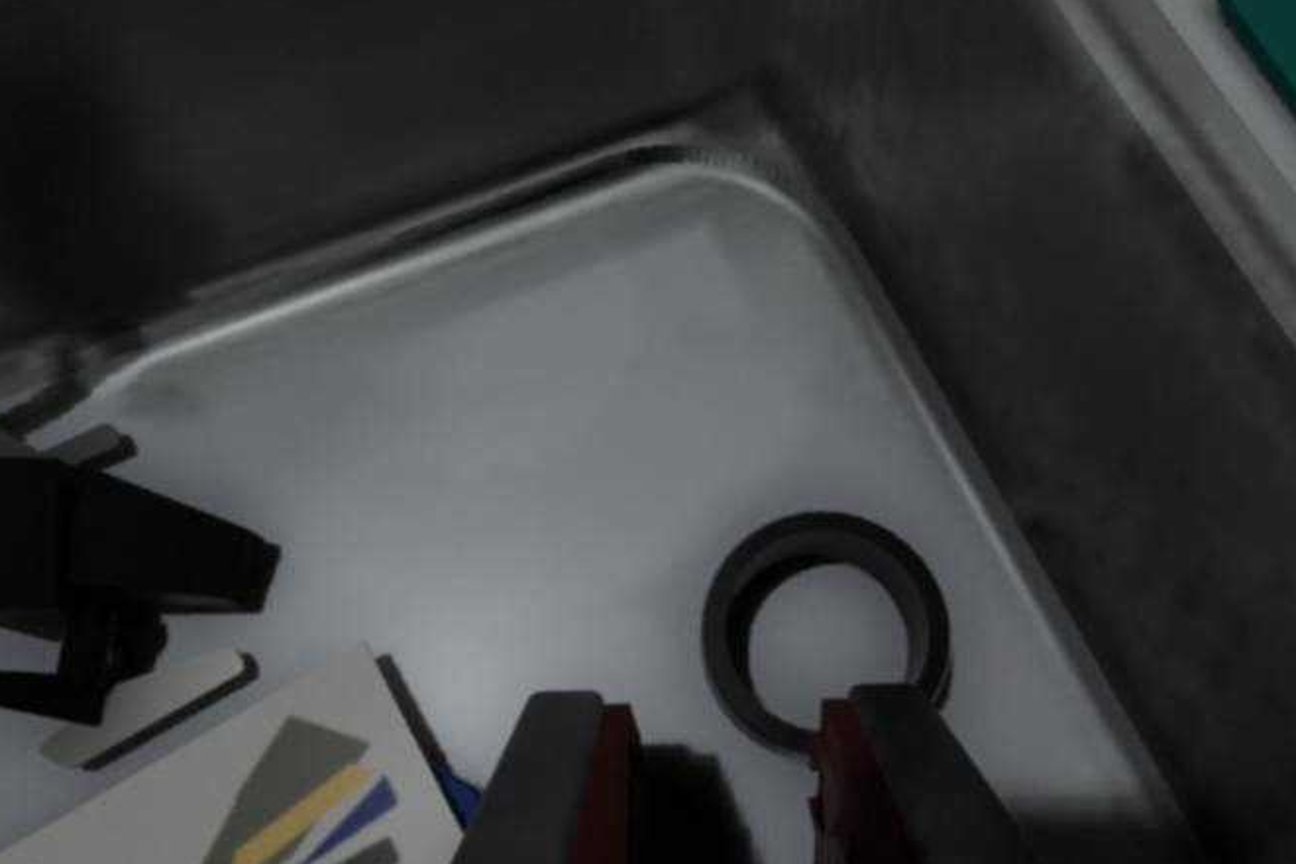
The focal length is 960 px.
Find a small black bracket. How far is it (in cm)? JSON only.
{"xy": [6, 535], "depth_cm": 8.3}
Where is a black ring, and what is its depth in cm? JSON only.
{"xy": [933, 641], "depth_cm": 8.6}
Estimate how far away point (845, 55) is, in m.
0.094
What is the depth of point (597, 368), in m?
0.104
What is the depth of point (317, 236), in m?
0.104
